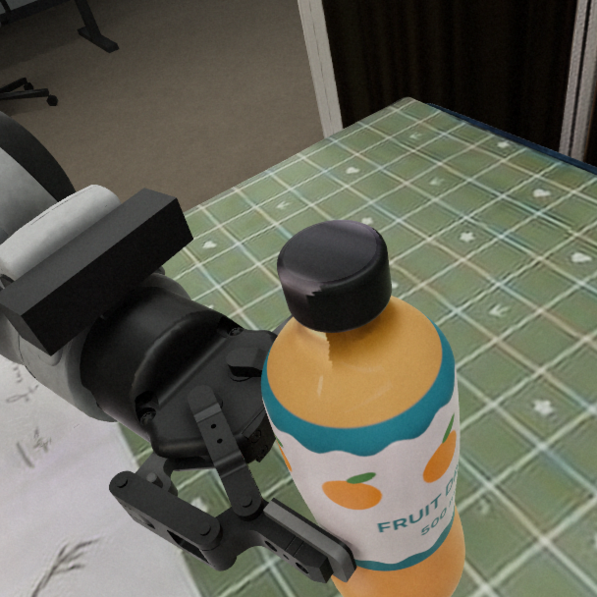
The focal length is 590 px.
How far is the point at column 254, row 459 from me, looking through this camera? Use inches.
About 10.6 inches.
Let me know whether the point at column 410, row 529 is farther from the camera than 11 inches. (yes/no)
No.
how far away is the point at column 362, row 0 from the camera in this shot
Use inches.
About 44.3 inches.
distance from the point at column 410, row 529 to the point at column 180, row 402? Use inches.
About 5.0 inches.
